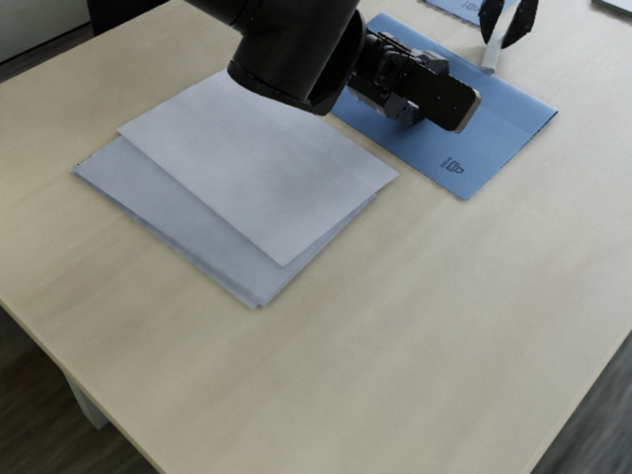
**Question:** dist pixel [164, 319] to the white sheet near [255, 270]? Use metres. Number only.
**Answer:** 0.110

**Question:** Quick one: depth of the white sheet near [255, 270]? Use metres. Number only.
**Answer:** 0.730

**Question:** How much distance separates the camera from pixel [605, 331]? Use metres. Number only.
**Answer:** 0.722

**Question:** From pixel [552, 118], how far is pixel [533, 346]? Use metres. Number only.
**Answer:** 0.374

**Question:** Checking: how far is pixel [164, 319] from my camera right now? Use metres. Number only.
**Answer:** 0.690

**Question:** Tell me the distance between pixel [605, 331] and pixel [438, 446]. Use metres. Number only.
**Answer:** 0.239

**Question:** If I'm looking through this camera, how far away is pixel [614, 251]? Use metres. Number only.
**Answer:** 0.792

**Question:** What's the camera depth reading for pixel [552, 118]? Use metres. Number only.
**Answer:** 0.931

